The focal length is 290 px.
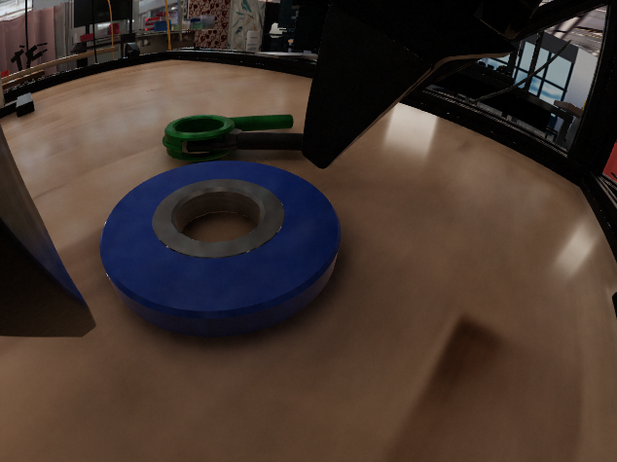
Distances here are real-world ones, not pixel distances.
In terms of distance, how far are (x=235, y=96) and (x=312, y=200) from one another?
177 mm

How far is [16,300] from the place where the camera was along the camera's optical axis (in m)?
0.014

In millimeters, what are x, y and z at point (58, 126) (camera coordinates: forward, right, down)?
(147, -185, -77)

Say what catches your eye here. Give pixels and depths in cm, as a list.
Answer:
- blue plate (270, 288): 5.4 cm
- collar (197, 126): 12.6 cm

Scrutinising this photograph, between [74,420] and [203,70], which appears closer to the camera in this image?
[74,420]

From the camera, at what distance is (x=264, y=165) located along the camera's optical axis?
0.311 feet

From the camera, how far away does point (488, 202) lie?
0.390ft

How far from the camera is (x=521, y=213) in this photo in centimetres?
11.7

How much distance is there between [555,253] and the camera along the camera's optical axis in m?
0.094

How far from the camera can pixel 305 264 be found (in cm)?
6.1

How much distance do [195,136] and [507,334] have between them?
125 mm

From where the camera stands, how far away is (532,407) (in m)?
0.043

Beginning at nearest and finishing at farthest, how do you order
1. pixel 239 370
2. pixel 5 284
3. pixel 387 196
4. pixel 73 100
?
1. pixel 5 284
2. pixel 239 370
3. pixel 387 196
4. pixel 73 100

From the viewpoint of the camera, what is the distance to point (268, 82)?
281 millimetres

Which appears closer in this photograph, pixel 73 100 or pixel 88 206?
pixel 88 206

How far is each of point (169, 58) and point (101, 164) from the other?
0.559 meters

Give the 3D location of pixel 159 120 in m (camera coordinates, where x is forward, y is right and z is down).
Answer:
(0.155, -0.094, -0.070)

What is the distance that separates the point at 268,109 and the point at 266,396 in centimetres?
18.3
